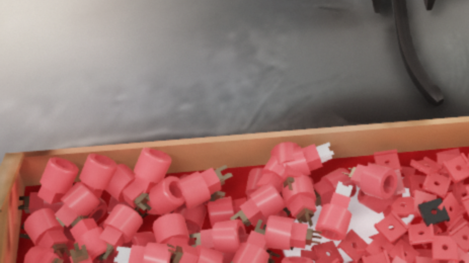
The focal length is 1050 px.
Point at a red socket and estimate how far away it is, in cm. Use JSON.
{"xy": [125, 215], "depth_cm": 56.0}
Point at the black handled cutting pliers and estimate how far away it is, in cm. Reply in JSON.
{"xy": [421, 82], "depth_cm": 64.0}
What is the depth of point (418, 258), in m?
0.568
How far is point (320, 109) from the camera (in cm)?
63.9
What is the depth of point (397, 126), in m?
0.591
